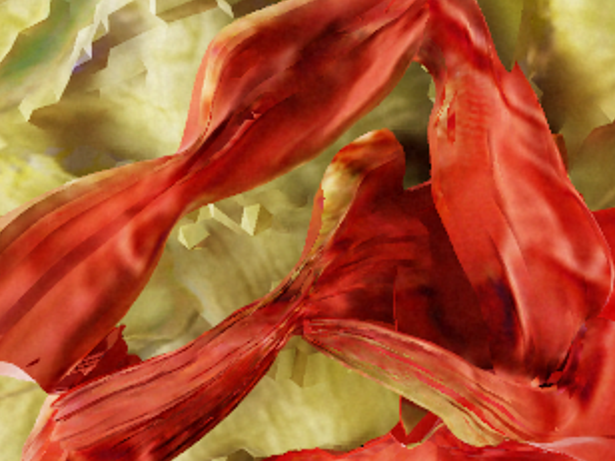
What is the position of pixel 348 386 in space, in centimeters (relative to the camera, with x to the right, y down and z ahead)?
(0.9, 3.3, 15.3)

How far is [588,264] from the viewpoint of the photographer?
110 millimetres

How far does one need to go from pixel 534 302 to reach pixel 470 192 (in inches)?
0.77

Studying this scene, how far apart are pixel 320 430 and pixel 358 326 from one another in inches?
2.41

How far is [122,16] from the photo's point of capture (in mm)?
128

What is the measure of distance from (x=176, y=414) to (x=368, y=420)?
0.068 meters

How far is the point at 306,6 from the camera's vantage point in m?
0.110

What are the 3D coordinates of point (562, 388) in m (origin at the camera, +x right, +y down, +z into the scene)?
(0.040, 0.025, 0.109)

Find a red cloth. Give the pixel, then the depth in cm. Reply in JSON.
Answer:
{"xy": [598, 380], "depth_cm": 10.7}

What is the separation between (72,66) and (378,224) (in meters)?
0.059

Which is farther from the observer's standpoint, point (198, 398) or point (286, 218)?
point (286, 218)

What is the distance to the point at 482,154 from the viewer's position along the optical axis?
111 mm

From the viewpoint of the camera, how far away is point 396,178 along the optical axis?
0.129 meters

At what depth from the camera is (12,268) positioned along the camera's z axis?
0.289 feet

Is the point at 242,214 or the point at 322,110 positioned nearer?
the point at 322,110

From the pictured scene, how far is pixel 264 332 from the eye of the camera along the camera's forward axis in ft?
0.335

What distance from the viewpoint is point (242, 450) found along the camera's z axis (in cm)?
17.0
